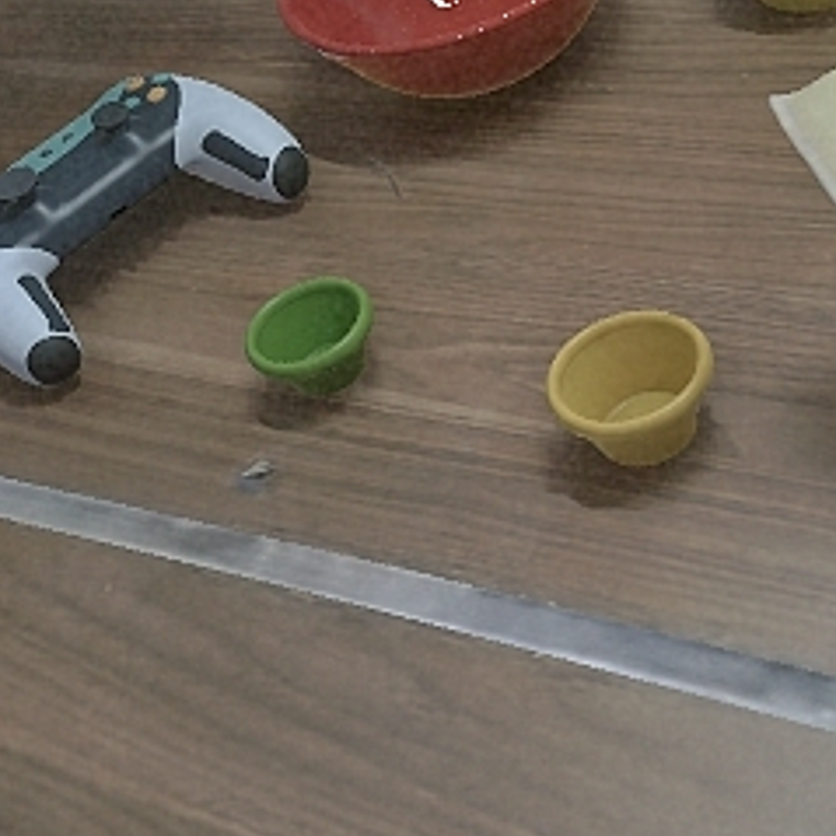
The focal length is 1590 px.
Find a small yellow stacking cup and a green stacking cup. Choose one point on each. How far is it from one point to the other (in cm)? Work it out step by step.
Small yellow stacking cup: pixel (631, 383), depth ~ 55.0 cm
Green stacking cup: pixel (327, 358), depth ~ 57.6 cm
Gap across the image ~ 11.0 cm
Depth gap = 57.6 - 55.0 = 2.6 cm
Total distance = sqrt(gap across the image**2 + depth gap**2) = sqrt(11.0**2 + 2.6**2) = 11.3 cm
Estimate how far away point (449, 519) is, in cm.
54.1
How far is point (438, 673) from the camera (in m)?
0.498
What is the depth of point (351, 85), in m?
0.747
